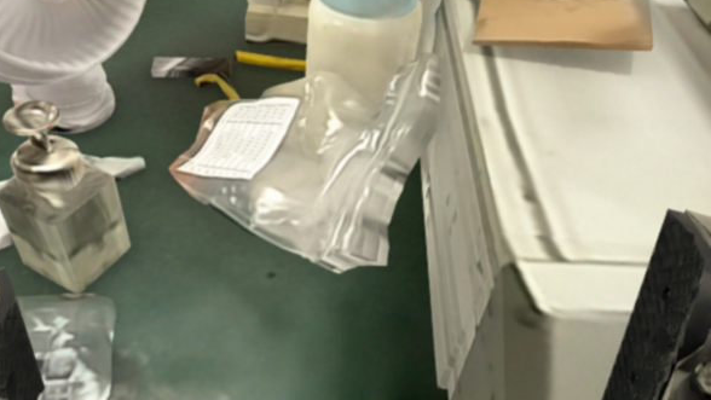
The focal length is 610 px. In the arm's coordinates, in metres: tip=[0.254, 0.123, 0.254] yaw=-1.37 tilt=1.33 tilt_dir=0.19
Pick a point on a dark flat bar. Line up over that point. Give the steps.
Dark flat bar: at (220, 68)
Where the gripper would land: below the picture
Offset right in the picture ≈ -0.081 m
Offset up in the picture ≈ 0.388 m
Picture right, in the arm's axes = (cos(yaw), sin(yaw)) = (cos(-1.37), sin(-1.37)) = (0.199, -0.980)
Picture up, in the arm's axes = (-sin(yaw), cos(yaw)) = (0.980, 0.199)
Move = offset right × picture right + offset up × picture up = -0.081 × (0.199, -0.980) + 0.388 × (0.980, 0.199) = (0.364, 0.157) m
Target = tip + move = (0.254, 0.123) + (0.364, 0.157) = (0.618, 0.280) m
Length of the move = √(0.364² + 0.157²) = 0.396 m
Lined up already (within 0.02 m)? 0.396 ≥ 0.02, so no
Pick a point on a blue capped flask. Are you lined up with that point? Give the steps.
Blue capped flask: at (377, 61)
Where the gripper would land: below the picture
Offset right in the picture ≈ 0.043 m
Offset up in the picture ≈ 0.276 m
Picture right, in the arm's axes = (cos(yaw), sin(yaw)) = (cos(-1.37), sin(-1.37)) = (0.199, -0.980)
Picture up, in the arm's axes = (-sin(yaw), cos(yaw)) = (0.980, 0.199)
Move = offset right × picture right + offset up × picture up = 0.043 × (0.199, -0.980) + 0.276 × (0.980, 0.199) = (0.279, 0.013) m
Target = tip + move = (0.254, 0.123) + (0.279, 0.013) = (0.533, 0.136) m
Length of the move = √(0.279² + 0.013²) = 0.279 m
Lined up (within 0.02 m)? 0.279 ≥ 0.02, so no
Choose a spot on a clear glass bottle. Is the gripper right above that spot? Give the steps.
Clear glass bottle: at (90, 236)
Where the gripper would land: below the picture
Offset right in the picture ≈ -0.125 m
Offset up in the picture ≈ 0.151 m
Picture right, in the arm's axes = (cos(yaw), sin(yaw)) = (cos(-1.37), sin(-1.37)) = (0.199, -0.980)
Picture up, in the arm's axes = (-sin(yaw), cos(yaw)) = (0.980, 0.199)
Move = offset right × picture right + offset up × picture up = -0.125 × (0.199, -0.980) + 0.151 × (0.980, 0.199) = (0.123, 0.153) m
Target = tip + move = (0.254, 0.123) + (0.123, 0.153) = (0.377, 0.276) m
Length of the move = √(0.123² + 0.153²) = 0.196 m
Lined up (within 0.02 m)? 0.196 ≥ 0.02, so no
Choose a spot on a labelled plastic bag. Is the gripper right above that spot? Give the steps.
Labelled plastic bag: at (247, 158)
Where the gripper would land: below the picture
Offset right in the picture ≈ -0.041 m
Offset up in the picture ≈ 0.222 m
Picture right, in the arm's axes = (cos(yaw), sin(yaw)) = (cos(-1.37), sin(-1.37)) = (0.199, -0.980)
Picture up, in the arm's axes = (-sin(yaw), cos(yaw)) = (0.980, 0.199)
Move = offset right × picture right + offset up × picture up = -0.041 × (0.199, -0.980) + 0.222 × (0.980, 0.199) = (0.209, 0.084) m
Target = tip + move = (0.254, 0.123) + (0.209, 0.084) = (0.463, 0.207) m
Length of the move = √(0.209² + 0.084²) = 0.225 m
Lined up (within 0.02 m)? 0.225 ≥ 0.02, so no
